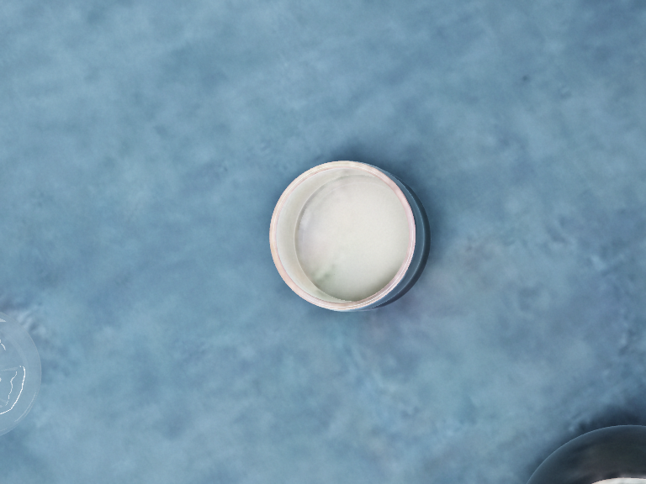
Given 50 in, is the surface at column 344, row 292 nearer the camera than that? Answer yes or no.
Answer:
Yes.
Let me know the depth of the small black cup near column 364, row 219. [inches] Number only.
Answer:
28.5
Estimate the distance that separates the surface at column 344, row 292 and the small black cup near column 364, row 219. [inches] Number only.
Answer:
1.2
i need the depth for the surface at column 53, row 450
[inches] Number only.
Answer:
29.6
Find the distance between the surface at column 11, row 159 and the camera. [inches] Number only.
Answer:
29.9
